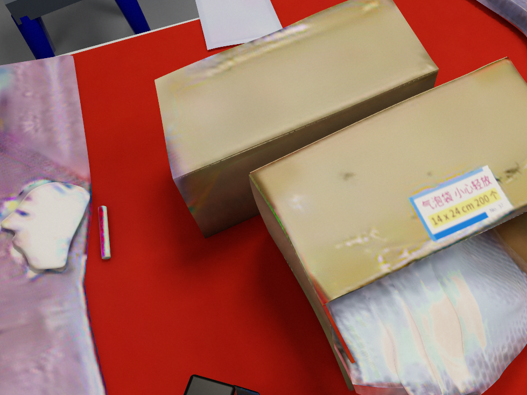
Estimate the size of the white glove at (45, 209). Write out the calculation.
Actual span ≈ 11.5 cm
Opposite edges: (27, 259), (56, 182)
Span in pixels = √((56 − 27)² + (259 − 182)²) = 82 px
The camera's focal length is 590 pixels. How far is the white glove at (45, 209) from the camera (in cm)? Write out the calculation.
Distance from the camera = focal length × actual span / span in pixels = 590 × 11.5 / 82 = 82.7 cm
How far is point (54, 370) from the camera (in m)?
0.73
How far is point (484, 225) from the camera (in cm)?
59.8
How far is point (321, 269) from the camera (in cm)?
58.9
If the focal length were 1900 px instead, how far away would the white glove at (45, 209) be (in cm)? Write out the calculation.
Distance from the camera = focal length × actual span / span in pixels = 1900 × 11.5 / 82 = 266.5 cm
